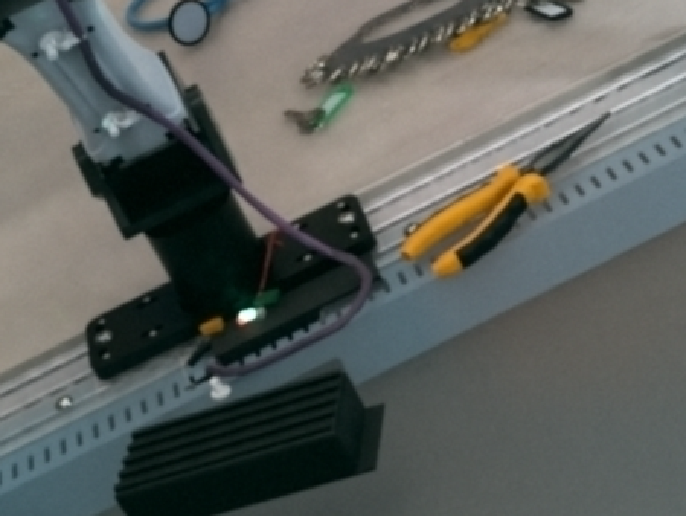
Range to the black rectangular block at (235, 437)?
As far as I can tell, the black rectangular block at (235, 437) is 100 cm from the camera.
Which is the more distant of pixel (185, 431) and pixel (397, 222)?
For pixel (185, 431) versus pixel (397, 222), the deeper object is pixel (397, 222).
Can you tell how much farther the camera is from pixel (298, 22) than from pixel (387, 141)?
The depth of pixel (298, 22) minus the depth of pixel (387, 141) comes out to 26 cm.
